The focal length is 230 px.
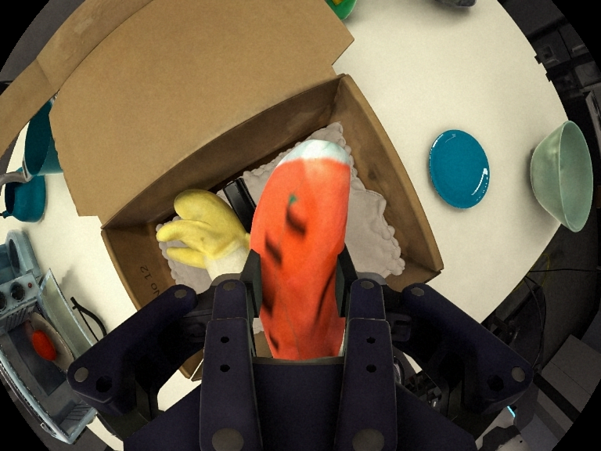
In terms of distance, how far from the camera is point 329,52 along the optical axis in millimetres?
129

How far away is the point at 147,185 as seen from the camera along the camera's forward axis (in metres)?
0.14

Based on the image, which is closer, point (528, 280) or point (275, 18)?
point (275, 18)

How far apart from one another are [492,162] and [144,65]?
41.3 cm

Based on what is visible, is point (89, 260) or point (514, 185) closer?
point (514, 185)

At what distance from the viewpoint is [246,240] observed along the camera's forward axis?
20.1 centimetres

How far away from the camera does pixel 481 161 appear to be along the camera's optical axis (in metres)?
0.23

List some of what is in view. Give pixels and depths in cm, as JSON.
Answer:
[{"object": "toy watermelon slice", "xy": [296, 204], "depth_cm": 9.5}, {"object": "black rectangular block", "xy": [239, 188], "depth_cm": 20.4}, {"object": "light green bowl", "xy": [550, 156], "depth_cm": 17.1}, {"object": "small blue plate", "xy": [461, 171], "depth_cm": 24.0}, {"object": "plush banana", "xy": [215, 244], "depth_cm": 18.2}]

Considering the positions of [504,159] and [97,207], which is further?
[504,159]

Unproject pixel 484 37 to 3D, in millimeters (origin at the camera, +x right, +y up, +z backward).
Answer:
(308, 316, -208)

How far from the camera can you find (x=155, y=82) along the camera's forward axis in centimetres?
12.4

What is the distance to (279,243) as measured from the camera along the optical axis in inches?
4.01

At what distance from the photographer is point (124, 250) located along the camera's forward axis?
0.534 ft

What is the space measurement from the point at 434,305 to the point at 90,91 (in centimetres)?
27.5

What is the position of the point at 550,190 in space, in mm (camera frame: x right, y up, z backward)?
(341, 48, -181)

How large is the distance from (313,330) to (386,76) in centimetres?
28.2

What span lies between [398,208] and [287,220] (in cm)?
10.6

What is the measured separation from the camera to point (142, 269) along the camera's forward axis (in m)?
0.18
